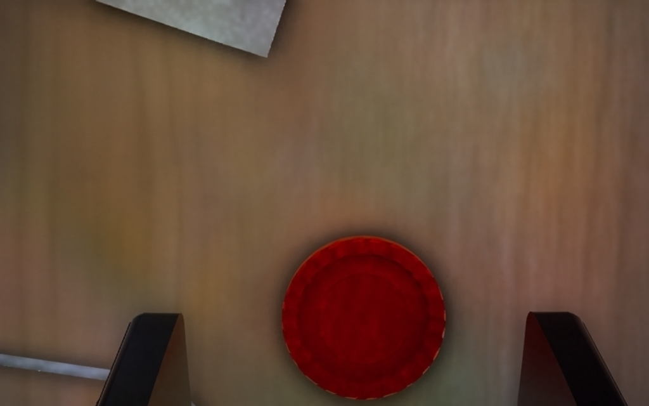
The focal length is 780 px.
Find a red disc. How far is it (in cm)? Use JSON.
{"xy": [374, 318], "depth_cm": 15.4}
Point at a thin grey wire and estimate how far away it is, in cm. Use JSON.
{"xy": [68, 366], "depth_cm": 15.7}
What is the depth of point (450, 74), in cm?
15.4
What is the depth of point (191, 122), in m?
0.155
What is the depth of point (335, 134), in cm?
15.5
